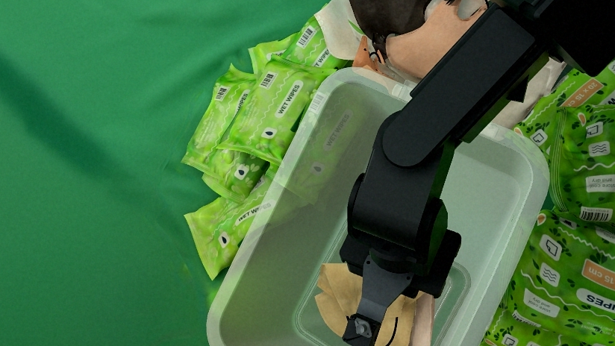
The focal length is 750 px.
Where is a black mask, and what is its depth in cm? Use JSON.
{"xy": [405, 11], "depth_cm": 90.2}
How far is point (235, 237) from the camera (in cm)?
90.5
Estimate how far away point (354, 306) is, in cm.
81.2
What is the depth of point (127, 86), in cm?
103.2
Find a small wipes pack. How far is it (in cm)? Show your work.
Pixel: (256, 134)
Edge pixels: (249, 153), (302, 64)
Apparent size = √((302 - 249)² + (153 - 64)²) = 104 px
True size ≈ 12.9 cm
Depth = focal length × true size / apparent size = 750 × 12.9 / 104 = 93.0 cm
